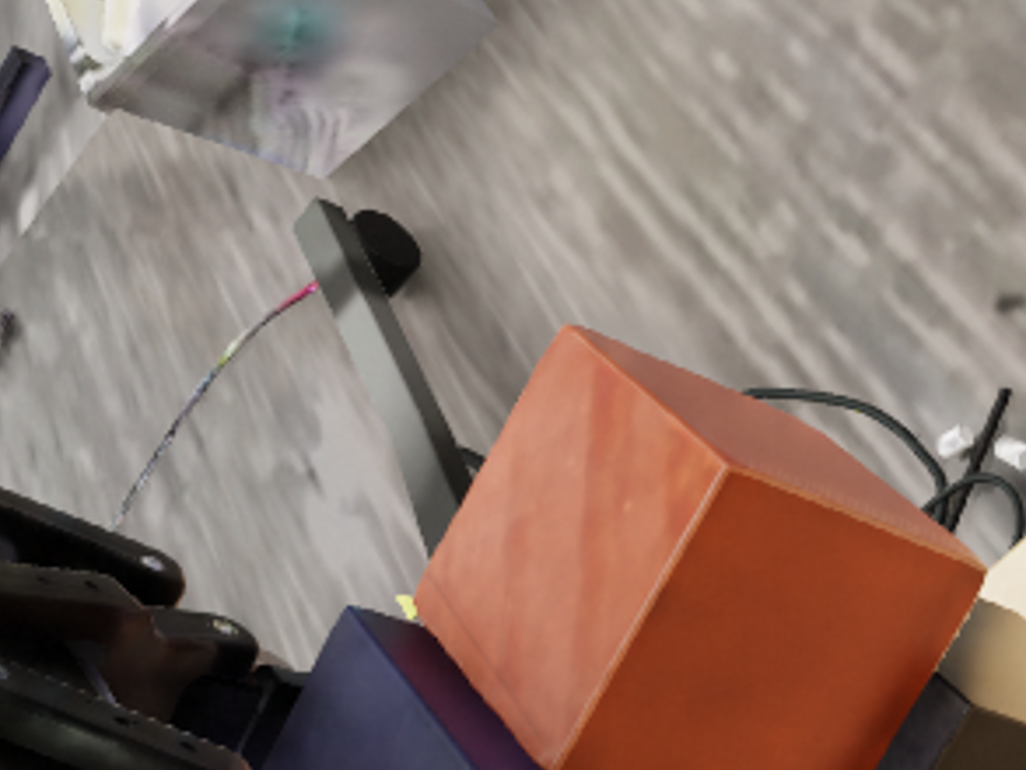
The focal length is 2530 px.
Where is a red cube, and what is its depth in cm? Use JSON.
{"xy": [677, 568], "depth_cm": 33.1}
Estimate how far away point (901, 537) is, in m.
0.343
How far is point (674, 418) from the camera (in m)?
0.339
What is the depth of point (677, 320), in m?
2.277
